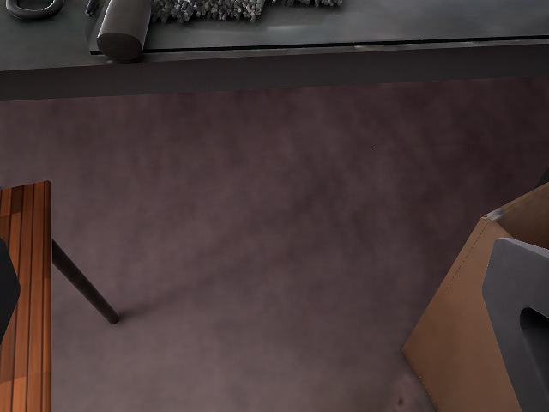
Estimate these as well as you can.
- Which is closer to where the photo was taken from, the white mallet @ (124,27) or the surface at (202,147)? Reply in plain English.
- That's the white mallet @ (124,27).
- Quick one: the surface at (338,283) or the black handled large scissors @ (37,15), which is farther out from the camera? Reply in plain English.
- Probably the surface at (338,283).
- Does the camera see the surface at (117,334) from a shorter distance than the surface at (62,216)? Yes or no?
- yes
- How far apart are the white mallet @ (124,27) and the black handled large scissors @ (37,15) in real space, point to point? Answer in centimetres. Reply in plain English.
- Approximately 12.6 cm.
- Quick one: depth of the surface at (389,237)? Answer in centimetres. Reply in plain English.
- The surface at (389,237) sits about 122.2 cm away.
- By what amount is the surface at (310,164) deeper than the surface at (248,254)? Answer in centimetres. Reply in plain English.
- 20.3 cm, approximately.
